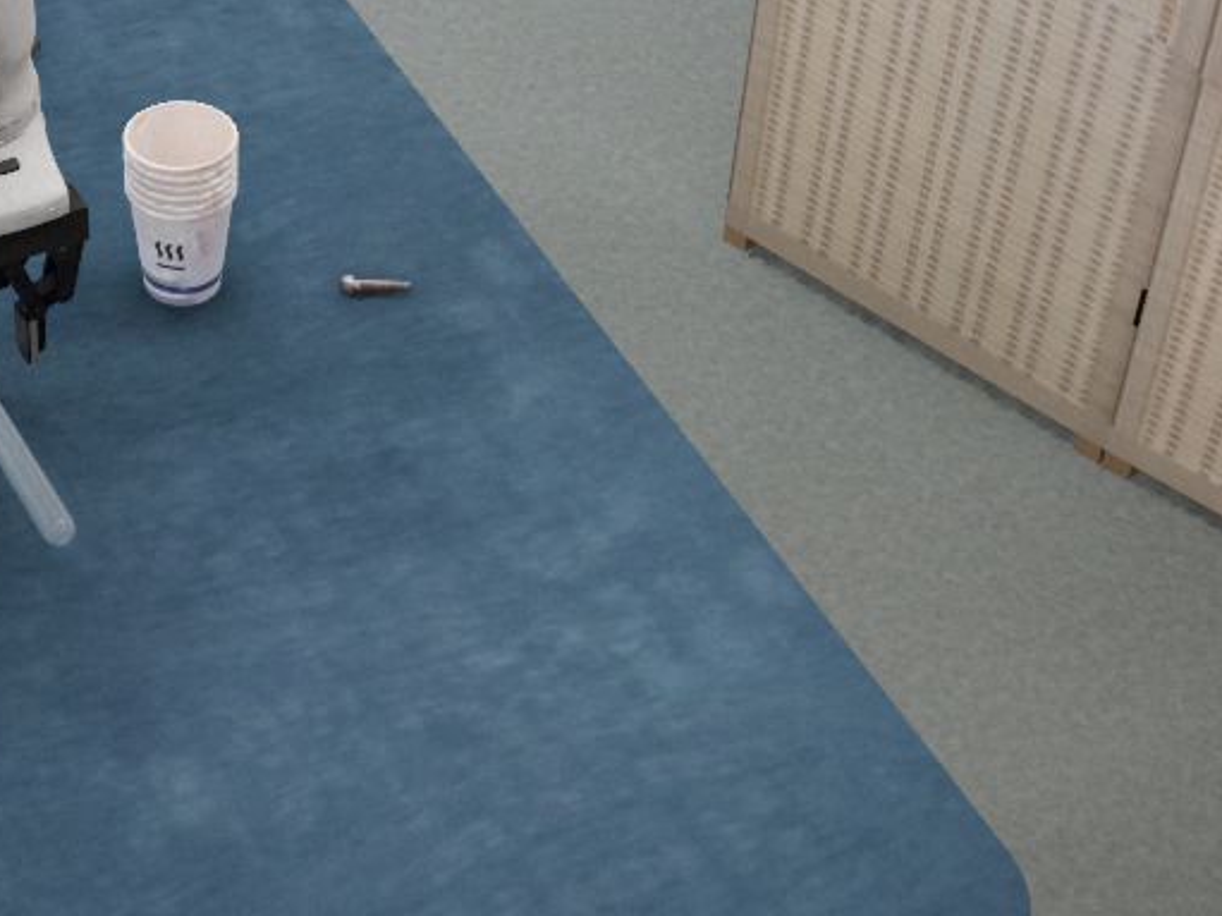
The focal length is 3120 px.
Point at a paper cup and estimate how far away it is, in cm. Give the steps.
Pixel: (161, 130)
Opposite edges: (124, 138), (236, 138)
Apparent span = 236 - 124 = 112 px
Physical span ~ 7.3 cm
Depth = focal length * physical span / apparent span = 3120 * 7.3 / 112 = 203.4 cm
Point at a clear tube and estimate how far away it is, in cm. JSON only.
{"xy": [60, 522], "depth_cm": 190.1}
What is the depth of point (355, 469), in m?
1.974
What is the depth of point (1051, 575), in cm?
296.7
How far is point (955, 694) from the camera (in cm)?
284.4
